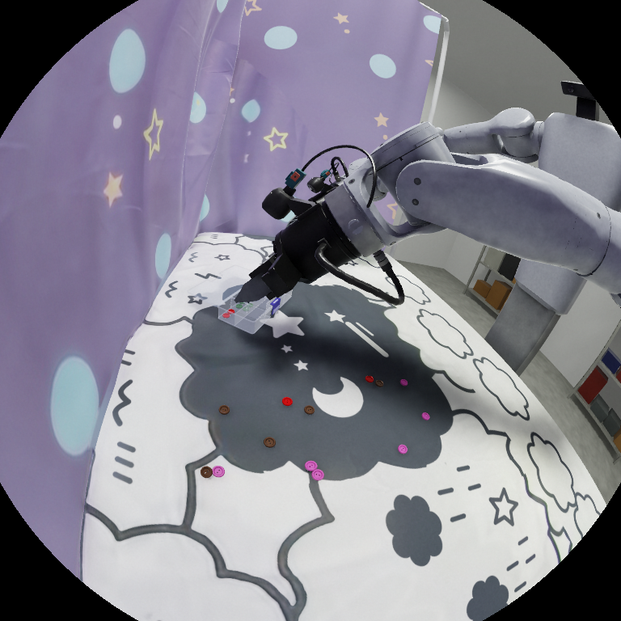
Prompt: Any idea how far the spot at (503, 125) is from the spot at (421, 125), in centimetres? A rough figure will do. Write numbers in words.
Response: forty-eight centimetres

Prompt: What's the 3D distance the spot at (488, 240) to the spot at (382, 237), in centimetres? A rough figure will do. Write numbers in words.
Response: ten centimetres

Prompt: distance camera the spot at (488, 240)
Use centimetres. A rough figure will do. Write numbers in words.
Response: sixteen centimetres

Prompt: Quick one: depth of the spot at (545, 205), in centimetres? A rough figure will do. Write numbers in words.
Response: eleven centimetres

